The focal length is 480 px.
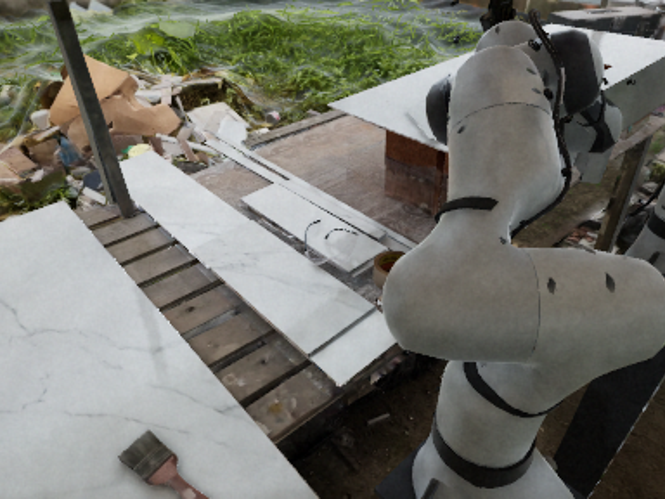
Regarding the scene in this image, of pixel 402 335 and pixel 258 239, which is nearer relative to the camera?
pixel 402 335

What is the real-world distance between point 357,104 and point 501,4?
0.422 metres

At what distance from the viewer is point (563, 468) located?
54.53 inches

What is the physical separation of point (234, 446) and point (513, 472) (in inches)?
20.10

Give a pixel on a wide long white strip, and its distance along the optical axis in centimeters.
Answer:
[262, 172], 162.1 centimeters

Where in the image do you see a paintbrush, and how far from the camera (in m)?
[161,470], 0.814 m

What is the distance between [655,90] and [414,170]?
987mm

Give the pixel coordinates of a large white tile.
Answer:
[42, 319]

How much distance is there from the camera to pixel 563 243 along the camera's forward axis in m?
2.859

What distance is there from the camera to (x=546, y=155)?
476 mm

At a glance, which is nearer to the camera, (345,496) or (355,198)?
(355,198)

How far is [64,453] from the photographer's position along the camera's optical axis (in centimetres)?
84.1

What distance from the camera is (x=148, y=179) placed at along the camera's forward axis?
158.6cm

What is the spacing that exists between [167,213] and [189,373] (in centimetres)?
60.1

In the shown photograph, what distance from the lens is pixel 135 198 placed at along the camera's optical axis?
149.3cm

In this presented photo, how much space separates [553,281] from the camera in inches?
16.71

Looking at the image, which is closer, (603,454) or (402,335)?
(402,335)

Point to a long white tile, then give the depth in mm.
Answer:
(205, 222), 1378 mm

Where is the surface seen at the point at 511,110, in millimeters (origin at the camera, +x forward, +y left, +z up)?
(491, -179, 140)

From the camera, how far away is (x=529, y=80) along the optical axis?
512 millimetres

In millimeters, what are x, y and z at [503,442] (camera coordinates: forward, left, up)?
(512, -178, -203)
